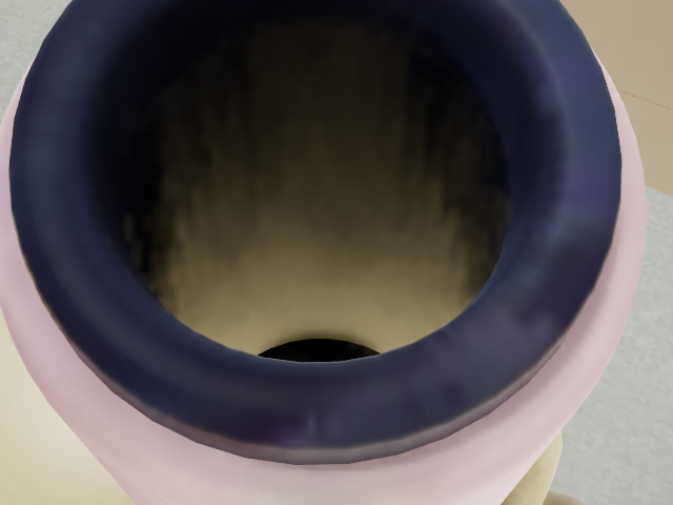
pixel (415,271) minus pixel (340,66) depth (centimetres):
3.9
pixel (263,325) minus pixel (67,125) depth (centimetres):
9.4
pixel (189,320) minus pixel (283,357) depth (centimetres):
-5.7
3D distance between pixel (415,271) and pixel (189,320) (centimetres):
2.5
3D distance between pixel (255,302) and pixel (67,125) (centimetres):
7.8
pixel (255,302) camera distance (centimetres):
12.8
